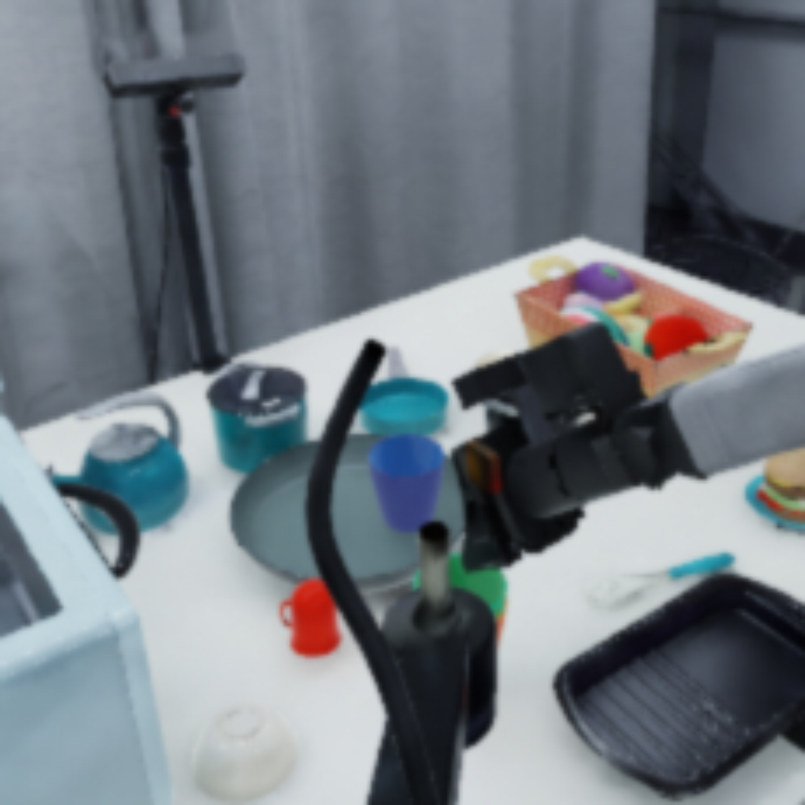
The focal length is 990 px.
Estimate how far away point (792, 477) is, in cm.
100.7
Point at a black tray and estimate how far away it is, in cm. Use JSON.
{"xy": [750, 635], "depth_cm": 88.3}
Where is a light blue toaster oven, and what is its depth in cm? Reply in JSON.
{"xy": [61, 736], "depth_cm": 62.4}
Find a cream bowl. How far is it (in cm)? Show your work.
Location: (232, 764)
Endpoints: (193, 750), (297, 750)
Apparent size = 297 − 193 = 104 px
True size ≈ 7.8 cm
Distance from the camera = focal length × true size / apparent size = 990 × 7.8 / 104 = 74.2 cm
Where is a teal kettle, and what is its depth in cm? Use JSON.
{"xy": [166, 488], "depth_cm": 102.8}
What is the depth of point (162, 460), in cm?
103.3
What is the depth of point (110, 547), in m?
1.003
